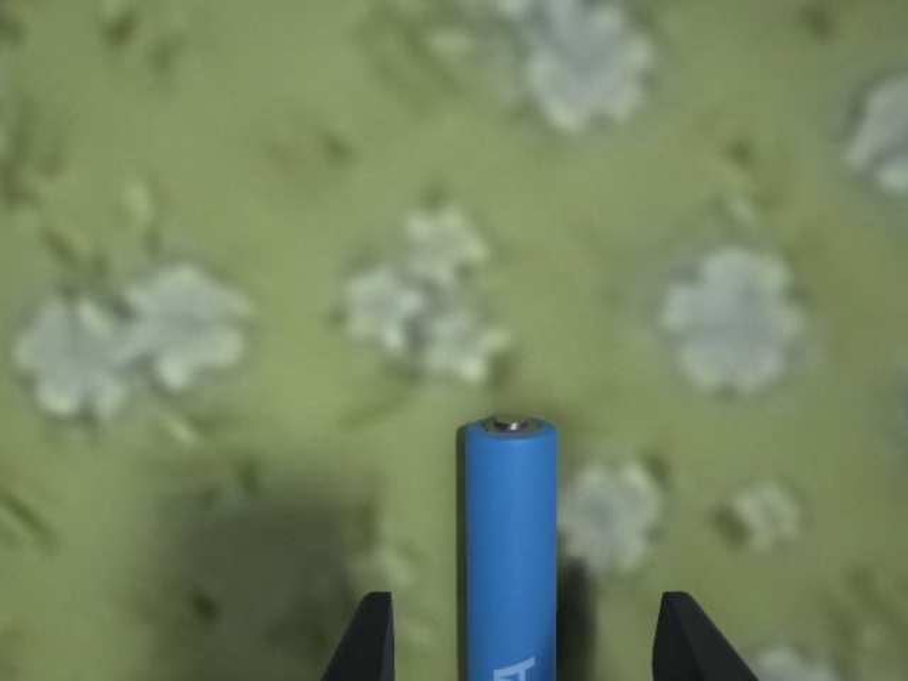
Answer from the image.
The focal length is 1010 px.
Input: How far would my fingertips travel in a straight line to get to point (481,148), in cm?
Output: From the end effector fingertips to point (481,148) it is 6.9 centimeters.
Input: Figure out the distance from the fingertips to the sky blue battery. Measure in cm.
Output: The distance separating the sky blue battery from the fingertips is 2.1 centimeters.
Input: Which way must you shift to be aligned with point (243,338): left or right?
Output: Relative to the end effector, point (243,338) falls on the left.
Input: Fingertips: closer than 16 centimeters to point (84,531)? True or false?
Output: true
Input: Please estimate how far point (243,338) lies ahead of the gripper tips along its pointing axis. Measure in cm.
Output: The remaining forward travel before the fingers are even with point (243,338) is 4.3 centimeters.
